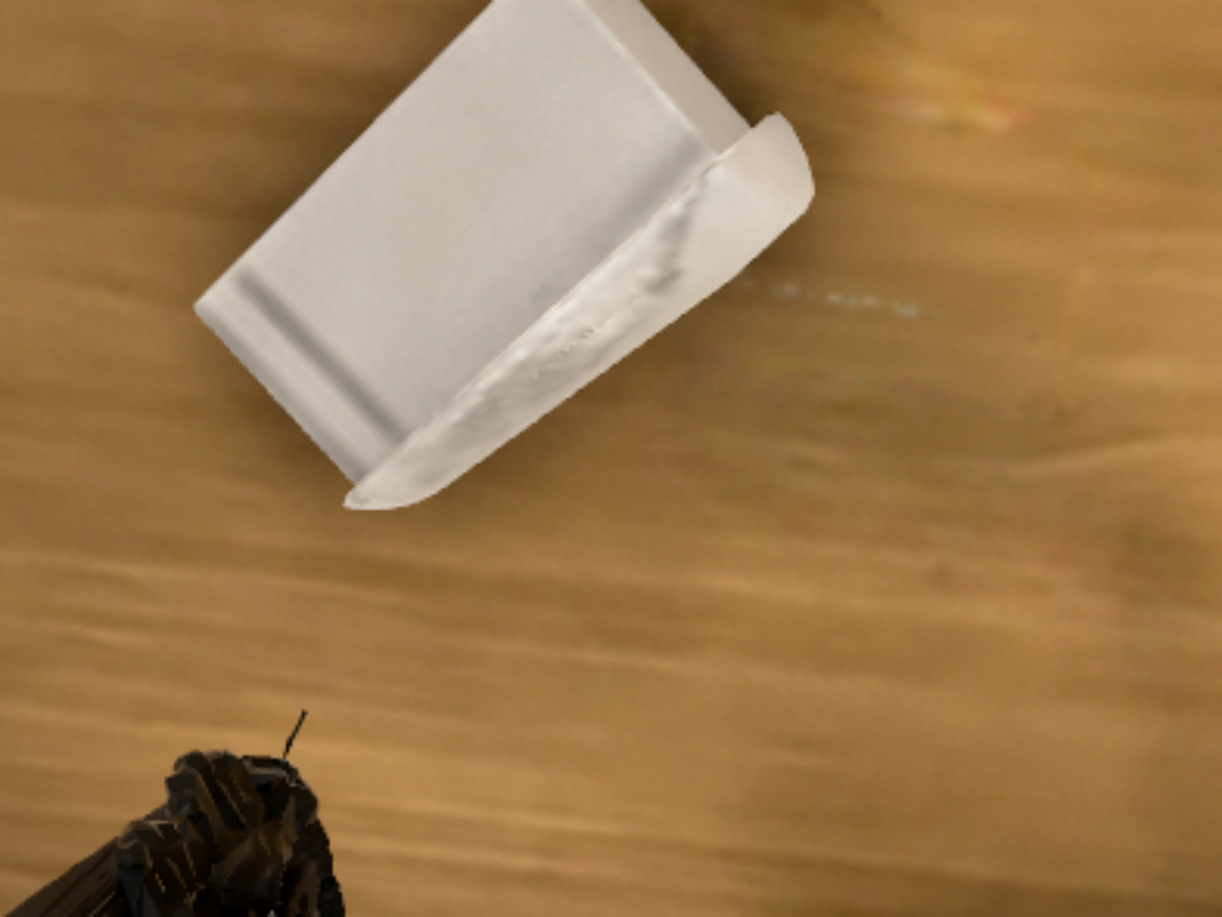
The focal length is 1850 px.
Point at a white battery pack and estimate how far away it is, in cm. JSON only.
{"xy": [517, 175], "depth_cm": 16.5}
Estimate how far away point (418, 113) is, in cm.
16.6
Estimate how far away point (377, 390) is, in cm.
17.5
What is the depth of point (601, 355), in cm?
16.9
